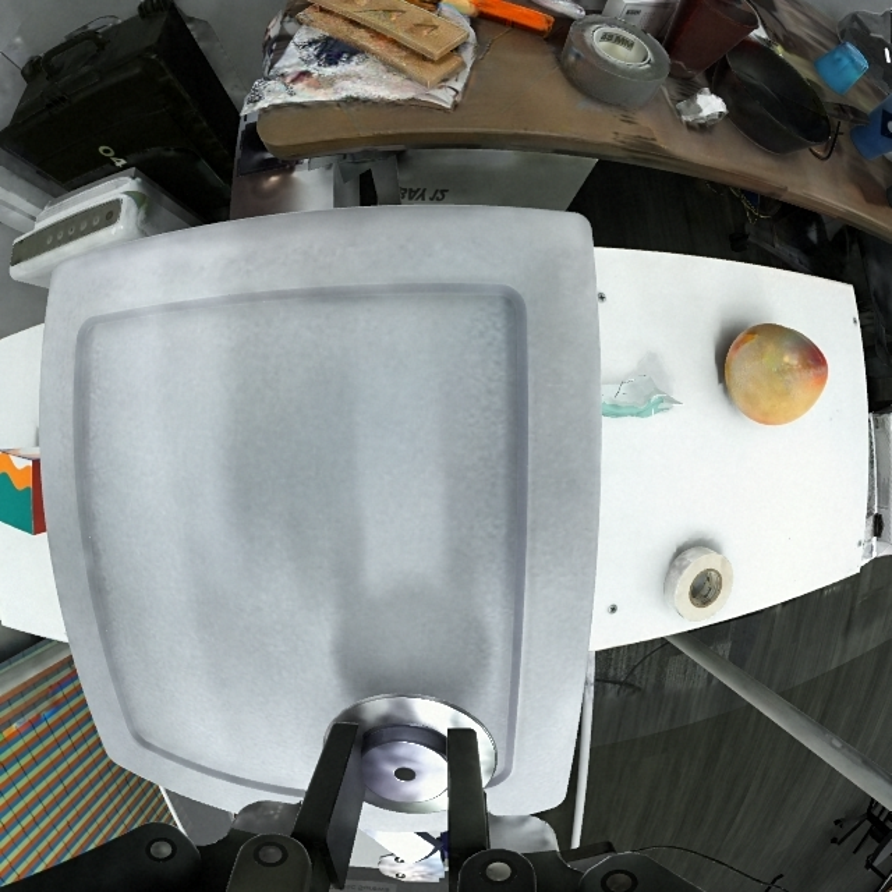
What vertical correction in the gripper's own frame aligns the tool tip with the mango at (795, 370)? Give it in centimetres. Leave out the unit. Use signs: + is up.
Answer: +11.6
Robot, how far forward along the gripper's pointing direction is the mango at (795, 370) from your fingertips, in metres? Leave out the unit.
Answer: 0.132
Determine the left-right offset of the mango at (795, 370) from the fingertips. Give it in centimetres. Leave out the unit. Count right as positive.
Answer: +23.0
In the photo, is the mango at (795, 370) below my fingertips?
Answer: no
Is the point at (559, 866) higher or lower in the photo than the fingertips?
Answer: lower
